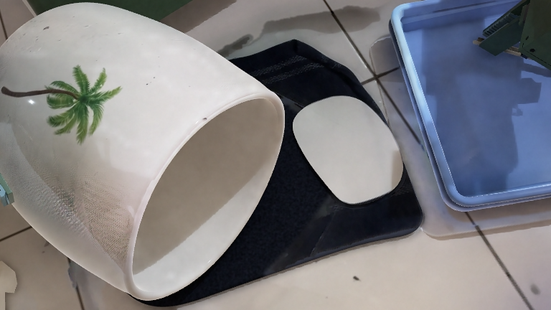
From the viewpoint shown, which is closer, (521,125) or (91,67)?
(91,67)

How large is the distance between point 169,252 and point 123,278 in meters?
0.122

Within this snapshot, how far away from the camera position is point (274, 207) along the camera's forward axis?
2.080ft

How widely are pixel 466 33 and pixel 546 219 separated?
240 millimetres

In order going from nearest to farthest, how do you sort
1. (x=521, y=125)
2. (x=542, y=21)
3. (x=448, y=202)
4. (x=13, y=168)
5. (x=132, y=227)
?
(x=132, y=227), (x=13, y=168), (x=542, y=21), (x=448, y=202), (x=521, y=125)

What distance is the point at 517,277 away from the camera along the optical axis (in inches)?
23.09

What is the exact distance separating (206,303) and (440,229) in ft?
0.832

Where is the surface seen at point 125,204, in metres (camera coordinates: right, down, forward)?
(-0.110, 0.037, 0.433)

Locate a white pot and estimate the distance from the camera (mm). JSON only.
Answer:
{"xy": [127, 196], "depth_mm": 431}

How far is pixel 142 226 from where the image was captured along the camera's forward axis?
623mm

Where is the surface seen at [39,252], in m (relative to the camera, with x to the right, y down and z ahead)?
(-0.256, 0.106, 0.642)

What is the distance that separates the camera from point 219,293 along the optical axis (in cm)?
60.4

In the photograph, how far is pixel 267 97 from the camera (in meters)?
0.503

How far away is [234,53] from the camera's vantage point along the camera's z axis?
74.4cm

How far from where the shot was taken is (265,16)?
0.767 meters

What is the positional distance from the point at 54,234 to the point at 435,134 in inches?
15.03

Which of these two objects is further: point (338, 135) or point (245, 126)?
point (338, 135)

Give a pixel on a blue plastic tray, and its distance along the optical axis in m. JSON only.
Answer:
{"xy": [429, 148], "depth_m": 0.618}

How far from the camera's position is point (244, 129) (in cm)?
60.5
